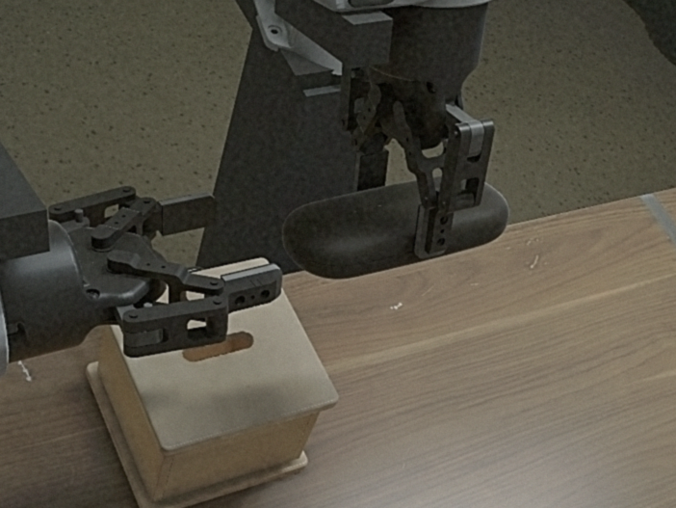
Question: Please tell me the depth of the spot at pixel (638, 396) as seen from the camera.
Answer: approx. 1110 millimeters

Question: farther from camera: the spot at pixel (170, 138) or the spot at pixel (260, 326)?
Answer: the spot at pixel (170, 138)

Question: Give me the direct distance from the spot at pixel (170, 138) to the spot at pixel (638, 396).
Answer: approx. 1490 millimeters

